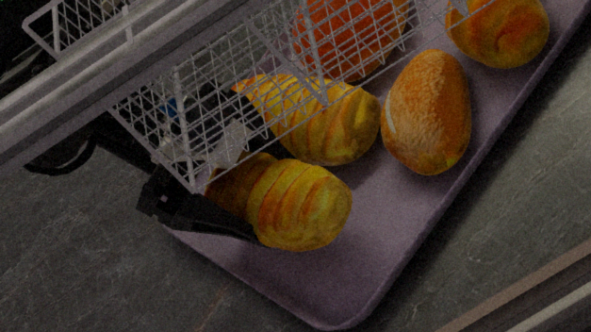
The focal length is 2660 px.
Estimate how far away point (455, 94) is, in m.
1.934
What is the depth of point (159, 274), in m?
2.071
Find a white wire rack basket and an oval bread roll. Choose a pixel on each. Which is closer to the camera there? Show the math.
White wire rack basket: pixel (180, 109), depth ≈ 173.1 cm
Oval bread roll: pixel (409, 110), depth ≈ 194.0 cm
Comparison: 173.1 < 194.0
Closer to the camera: white wire rack basket
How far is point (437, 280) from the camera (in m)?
1.888
